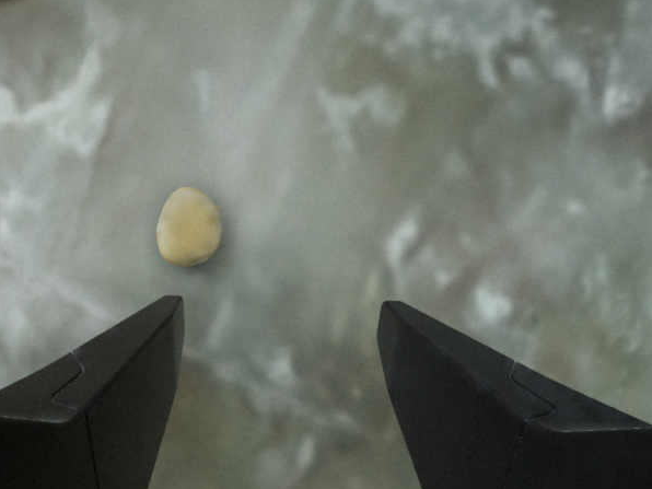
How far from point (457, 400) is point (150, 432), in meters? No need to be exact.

Going straight from point (150, 432) to point (457, 400) covers 0.05 meters.

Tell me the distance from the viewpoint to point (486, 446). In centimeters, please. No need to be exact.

The distance from the camera to point (486, 446) is 7 centimeters.

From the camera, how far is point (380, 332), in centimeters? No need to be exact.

Relative to the camera, point (380, 332) sits at a depth of 11 centimeters.

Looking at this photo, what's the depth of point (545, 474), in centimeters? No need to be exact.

From where the picture was taken, point (545, 474) is about 6 centimeters away.

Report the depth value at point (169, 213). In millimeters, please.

In this image, the depth of point (169, 213) is roughly 170 millimeters.

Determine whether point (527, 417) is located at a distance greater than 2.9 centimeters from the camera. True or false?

true

